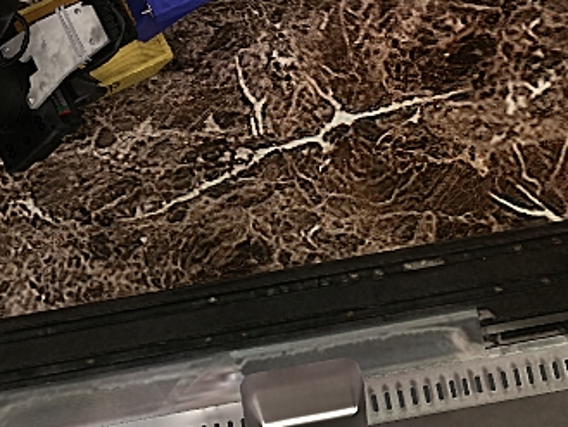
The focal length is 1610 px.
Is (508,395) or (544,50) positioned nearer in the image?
(508,395)

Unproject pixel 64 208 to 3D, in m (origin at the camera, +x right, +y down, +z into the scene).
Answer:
(-0.172, -0.004, 1.257)

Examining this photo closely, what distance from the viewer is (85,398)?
1.213m

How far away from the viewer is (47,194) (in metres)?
1.259

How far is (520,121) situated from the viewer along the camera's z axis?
1285mm

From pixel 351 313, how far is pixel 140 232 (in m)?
0.176

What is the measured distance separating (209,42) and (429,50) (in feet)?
0.581

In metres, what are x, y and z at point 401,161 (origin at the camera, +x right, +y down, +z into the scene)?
(0.093, -0.041, 1.273)

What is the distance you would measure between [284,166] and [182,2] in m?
0.156

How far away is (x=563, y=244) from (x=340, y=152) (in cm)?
18.8

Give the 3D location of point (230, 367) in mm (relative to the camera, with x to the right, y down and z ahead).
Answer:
(-41, 117, 1222)

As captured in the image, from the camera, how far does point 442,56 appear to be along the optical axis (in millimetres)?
1299

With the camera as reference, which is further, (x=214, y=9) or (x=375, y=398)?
(x=214, y=9)

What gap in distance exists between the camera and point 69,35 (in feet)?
3.776

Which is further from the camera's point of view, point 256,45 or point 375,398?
point 256,45

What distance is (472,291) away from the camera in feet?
4.115

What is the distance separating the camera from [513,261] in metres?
1.252

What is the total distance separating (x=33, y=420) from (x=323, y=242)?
261mm

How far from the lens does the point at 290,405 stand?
1.769 ft

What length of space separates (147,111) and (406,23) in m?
0.222

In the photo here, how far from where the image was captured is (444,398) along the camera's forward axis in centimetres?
122.0
